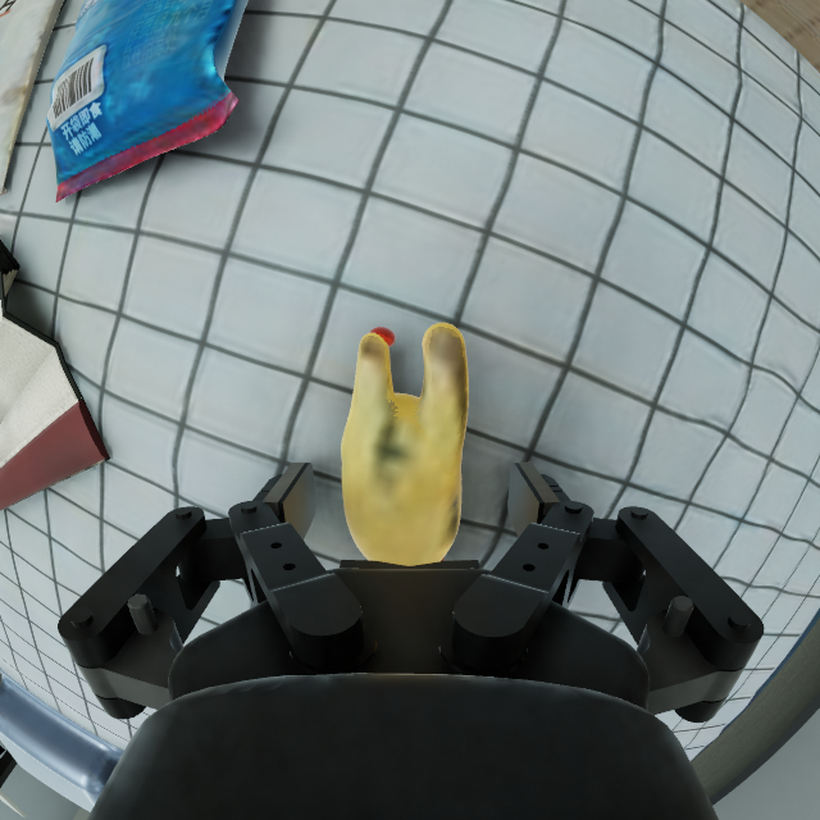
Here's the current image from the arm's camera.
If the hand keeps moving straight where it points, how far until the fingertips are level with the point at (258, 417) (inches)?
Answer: About 0.4 in.
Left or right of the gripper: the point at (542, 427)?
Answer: Right.
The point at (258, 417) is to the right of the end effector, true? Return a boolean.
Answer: False
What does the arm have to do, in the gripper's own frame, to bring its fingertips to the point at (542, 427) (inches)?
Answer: Right by 2.1 in, then up by 0.7 in, then forward by 0.5 in.
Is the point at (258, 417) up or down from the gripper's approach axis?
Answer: Up.
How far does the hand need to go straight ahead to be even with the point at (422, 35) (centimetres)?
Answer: About 0.9 cm.
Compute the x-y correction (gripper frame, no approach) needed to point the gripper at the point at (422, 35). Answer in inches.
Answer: Right by 0.2 in, then up by 7.2 in.
